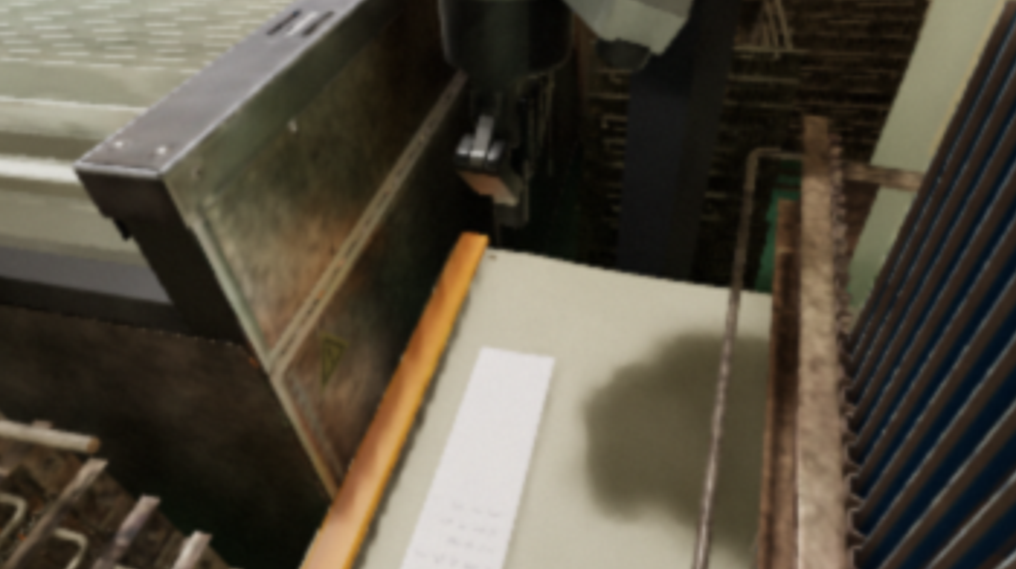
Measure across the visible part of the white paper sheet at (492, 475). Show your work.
Real span ~ 6.8 cm
Opposite edges: (441, 462), (522, 484)
Span in the image = sqrt((522 - 441)**2 + (484 - 462)**2) = 84 px
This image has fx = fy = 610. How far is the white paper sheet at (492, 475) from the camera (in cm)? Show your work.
Depth = focal length * real span / span in the image = 610 * 6.8 / 84 = 49.4 cm
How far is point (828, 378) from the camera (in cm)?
27.0
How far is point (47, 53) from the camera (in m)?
0.501
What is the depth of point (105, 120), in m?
0.457
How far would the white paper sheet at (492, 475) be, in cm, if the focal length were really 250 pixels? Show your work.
Depth = focal length * real span / span in the image = 250 * 6.8 / 84 = 20.2 cm
